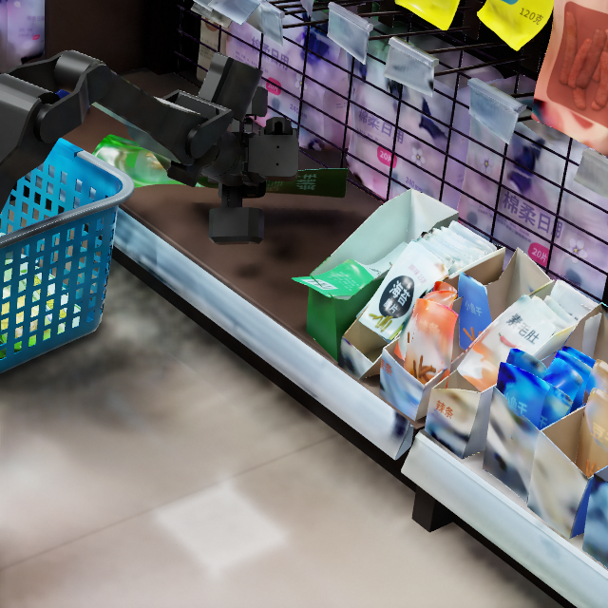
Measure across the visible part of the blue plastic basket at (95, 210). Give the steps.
True span ~ 27.3 cm
Opposite edges: (27, 360), (80, 148)
Span in pixels = sqrt((80 - 27)**2 + (360 - 148)**2) = 219 px
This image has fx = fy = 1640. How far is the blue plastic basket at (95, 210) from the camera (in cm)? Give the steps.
Depth = focal length * true span / span in pixels = 1640 * 27.3 / 219 = 204.4 cm
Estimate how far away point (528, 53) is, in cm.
185.7
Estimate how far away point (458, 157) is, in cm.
204.4
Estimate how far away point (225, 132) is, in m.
1.817
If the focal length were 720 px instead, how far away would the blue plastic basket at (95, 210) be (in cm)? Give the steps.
Depth = focal length * true span / span in pixels = 720 * 27.3 / 219 = 89.8 cm
